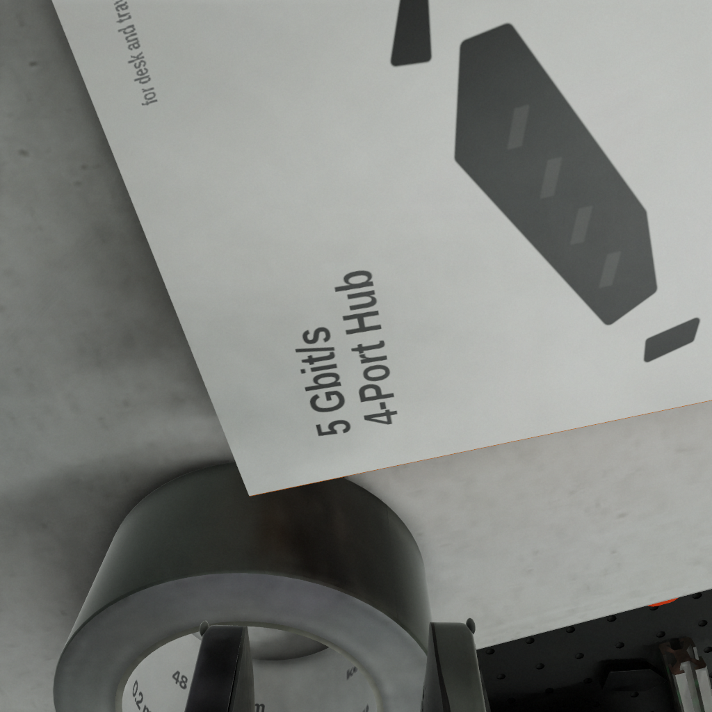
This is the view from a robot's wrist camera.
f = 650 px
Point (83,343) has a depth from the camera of 19.6 cm.
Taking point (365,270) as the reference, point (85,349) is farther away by 5.4 cm.
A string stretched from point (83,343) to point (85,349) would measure 0.2 cm.
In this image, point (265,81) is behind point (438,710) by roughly 2.8 cm.
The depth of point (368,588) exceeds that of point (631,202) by 4.4 cm.
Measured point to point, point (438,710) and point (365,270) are 8.5 cm apart.
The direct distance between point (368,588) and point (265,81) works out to 13.1 cm.
